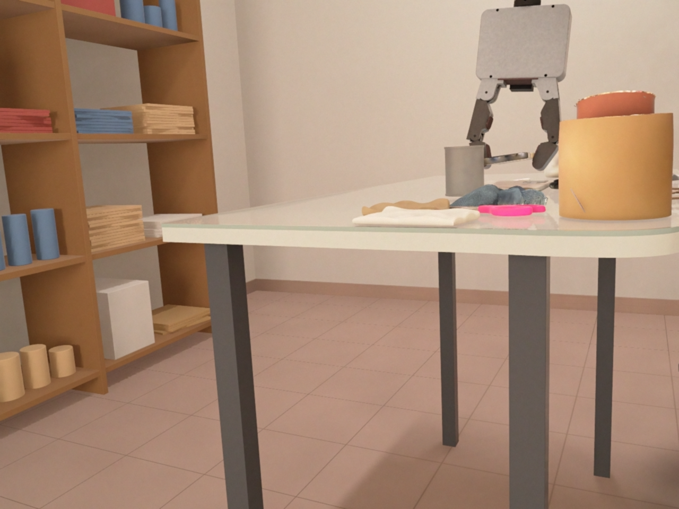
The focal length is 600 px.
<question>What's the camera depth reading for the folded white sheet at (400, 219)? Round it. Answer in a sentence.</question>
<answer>The depth is 26 inches.</answer>
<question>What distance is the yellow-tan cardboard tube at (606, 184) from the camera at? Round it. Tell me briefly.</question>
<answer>Somewhere near 24 inches.</answer>
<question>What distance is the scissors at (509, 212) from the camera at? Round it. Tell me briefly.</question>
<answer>27 inches.</answer>
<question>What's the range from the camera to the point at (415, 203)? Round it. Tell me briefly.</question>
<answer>Roughly 31 inches from the viewpoint.</answer>
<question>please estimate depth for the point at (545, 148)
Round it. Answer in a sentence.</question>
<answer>I'd estimate 42 inches.</answer>
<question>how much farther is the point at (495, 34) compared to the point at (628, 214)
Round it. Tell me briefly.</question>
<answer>Roughly 19 inches farther from the camera.</answer>
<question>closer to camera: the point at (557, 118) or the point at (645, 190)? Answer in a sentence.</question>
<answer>The point at (645, 190) is in front.</answer>
